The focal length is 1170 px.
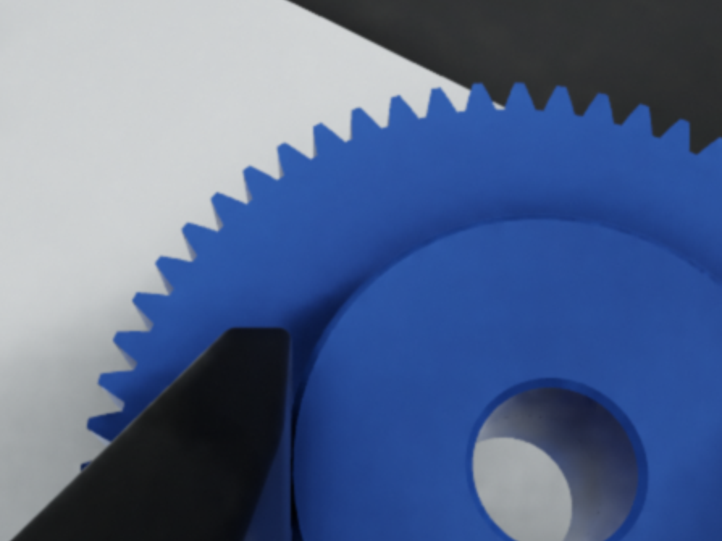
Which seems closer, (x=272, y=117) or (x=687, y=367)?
(x=687, y=367)

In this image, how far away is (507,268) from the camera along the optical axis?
0.08 m

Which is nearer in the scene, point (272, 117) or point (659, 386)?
point (659, 386)

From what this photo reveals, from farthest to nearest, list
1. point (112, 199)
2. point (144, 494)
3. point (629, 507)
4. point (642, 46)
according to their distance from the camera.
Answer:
point (642, 46)
point (112, 199)
point (629, 507)
point (144, 494)

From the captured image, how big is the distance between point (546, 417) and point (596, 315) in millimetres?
11

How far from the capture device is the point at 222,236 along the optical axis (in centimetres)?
8.8

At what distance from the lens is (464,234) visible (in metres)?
0.08

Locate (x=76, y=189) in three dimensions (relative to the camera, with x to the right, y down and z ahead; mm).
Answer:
(-37, -11, 152)

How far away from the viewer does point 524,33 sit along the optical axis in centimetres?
17.3

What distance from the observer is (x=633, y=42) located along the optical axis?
173mm

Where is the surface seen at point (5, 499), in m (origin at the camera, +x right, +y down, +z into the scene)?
(-0.042, 0.027, 0.138)

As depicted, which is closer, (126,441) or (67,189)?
(126,441)

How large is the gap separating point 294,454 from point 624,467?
22 mm

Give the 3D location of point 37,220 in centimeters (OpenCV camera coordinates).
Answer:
(-4.2, -0.6, 15.1)

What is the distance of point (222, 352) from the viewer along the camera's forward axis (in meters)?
0.07

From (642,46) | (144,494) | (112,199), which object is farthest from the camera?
(642,46)

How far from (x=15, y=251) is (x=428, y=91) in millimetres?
59

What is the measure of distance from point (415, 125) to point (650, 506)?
34 mm

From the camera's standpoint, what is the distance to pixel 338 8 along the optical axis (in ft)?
0.57

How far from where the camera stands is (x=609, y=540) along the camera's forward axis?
0.238 ft

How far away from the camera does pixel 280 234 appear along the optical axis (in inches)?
3.47
